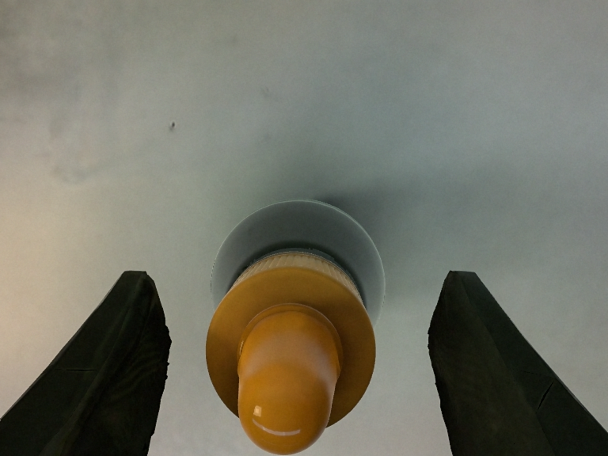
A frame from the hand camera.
What is the distance between the surface at [189, 248] and the surface at [524, 343], measured point to point?
18.8 cm

the surface at [189, 248] or the surface at [55, 368] nearer to camera
the surface at [55, 368]

Does the camera see the surface at [426, 124] from a shorter distance than the surface at [292, 275]?
no

I'd like the distance from the camera to the surface at [524, 343].
7.3 cm

How far away from the viewer does the surface at [332, 382] sit?
6.5 cm

Range to the surface at [285, 323]?
7.3 cm

how far is it the surface at [332, 382] to the surface at [292, 275]
2.2 cm

Distance, the surface at [55, 368] to the surface at [285, 323]?
3.4 cm

